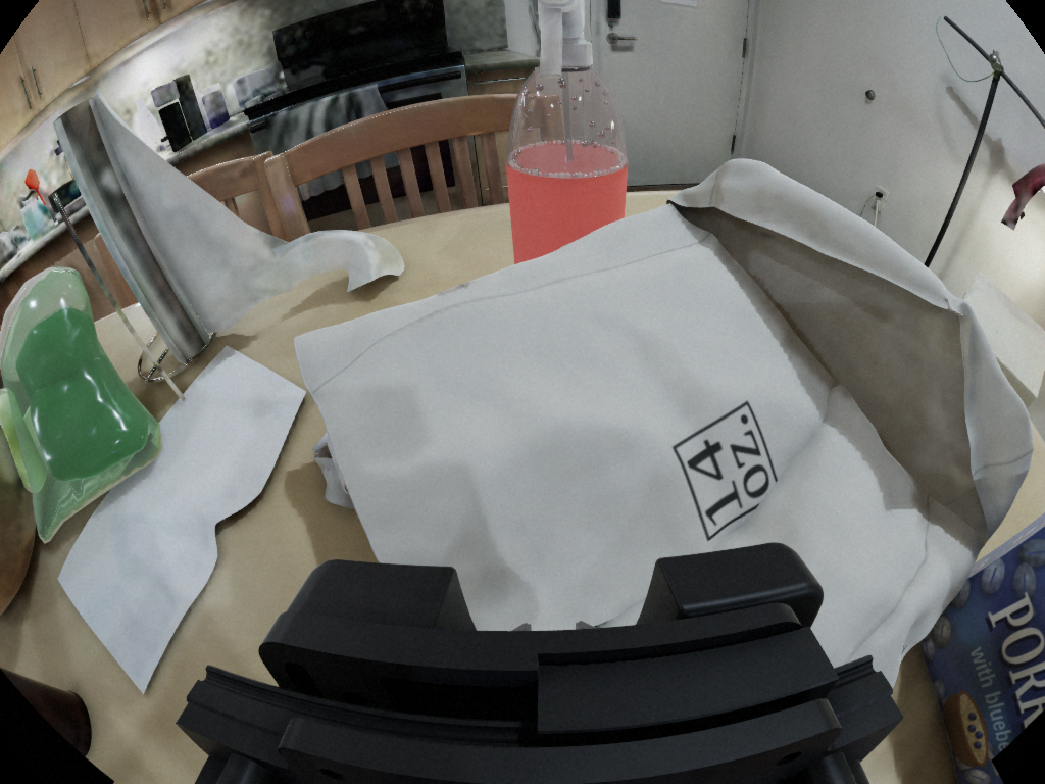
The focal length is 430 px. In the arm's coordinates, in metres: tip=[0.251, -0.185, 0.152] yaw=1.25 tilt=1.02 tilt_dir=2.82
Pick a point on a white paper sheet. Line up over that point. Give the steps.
White paper sheet: at (209, 459)
Going straight down, the gripper lands at: (552, 647)
Error right in the picture ≈ -0.256 m
Error up in the picture ≈ 0.108 m
Picture right, in the arm's axes = (cos(yaw), sin(yaw)) = (cos(1.25), sin(1.25)) = (0.315, 0.949)
Picture up, in the arm's axes = (-sin(yaw), cos(yaw)) = (-0.949, 0.315)
Move = error right * picture right + error up * picture up = -0.256 * (0.315, 0.949) + 0.108 * (-0.949, 0.315) = (-0.183, -0.209) m
Target = tip + move = (0.251, -0.185) + (-0.183, -0.209) = (0.068, -0.394) m
Distance to move = sqrt((-0.183)^2 + (-0.209)^2) = 0.278 m
Lined up before the move (within 0.02 m)? 0.278 >= 0.02, so no
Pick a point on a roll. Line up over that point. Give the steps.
Roll: at (170, 216)
Going straight down, the gripper lands at: (552, 647)
Error right in the picture ≈ -0.306 m
Error up in the picture ≈ 0.253 m
Picture right, in the arm's axes = (cos(yaw), sin(yaw)) = (cos(1.25), sin(1.25)) = (0.315, 0.949)
Picture up, in the arm's axes = (-sin(yaw), cos(yaw)) = (-0.949, 0.315)
Move = error right * picture right + error up * picture up = -0.306 * (0.315, 0.949) + 0.253 * (-0.949, 0.315) = (-0.336, -0.211) m
Target = tip + move = (0.251, -0.185) + (-0.336, -0.211) = (-0.085, -0.396) m
Distance to move = sqrt((-0.336)^2 + (-0.211)^2) = 0.397 m
Lined up before the move (within 0.02 m)? 0.397 >= 0.02, so no
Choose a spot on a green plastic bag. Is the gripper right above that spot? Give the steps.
Green plastic bag: at (70, 378)
Going straight down, the gripper lands at: (552, 647)
Error right in the picture ≈ -0.374 m
Error up in the picture ≈ 0.117 m
Picture right, in the arm's axes = (cos(yaw), sin(yaw)) = (cos(1.25), sin(1.25)) = (0.315, 0.949)
Picture up, in the arm's axes = (-sin(yaw), cos(yaw)) = (-0.949, 0.315)
Move = error right * picture right + error up * picture up = -0.374 * (0.315, 0.949) + 0.117 * (-0.949, 0.315) = (-0.229, -0.318) m
Target = tip + move = (0.251, -0.185) + (-0.229, -0.318) = (0.022, -0.503) m
Distance to move = sqrt((-0.229)^2 + (-0.318)^2) = 0.392 m
Lined up (within 0.02 m)? 0.392 >= 0.02, so no
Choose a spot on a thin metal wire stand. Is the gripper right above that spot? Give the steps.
Thin metal wire stand: at (70, 230)
Going straight down, the gripper lands at: (552, 647)
Error right in the picture ≈ -0.328 m
Error up in the picture ≈ 0.171 m
Picture right, in the arm's axes = (cos(yaw), sin(yaw)) = (cos(1.25), sin(1.25)) = (0.315, 0.949)
Picture up, in the arm's axes = (-sin(yaw), cos(yaw)) = (-0.949, 0.315)
Move = error right * picture right + error up * picture up = -0.328 * (0.315, 0.949) + 0.171 * (-0.949, 0.315) = (-0.266, -0.257) m
Target = tip + move = (0.251, -0.185) + (-0.266, -0.257) = (-0.015, -0.442) m
Distance to move = sqrt((-0.266)^2 + (-0.257)^2) = 0.370 m
Lined up (within 0.02 m)? 0.370 >= 0.02, so no
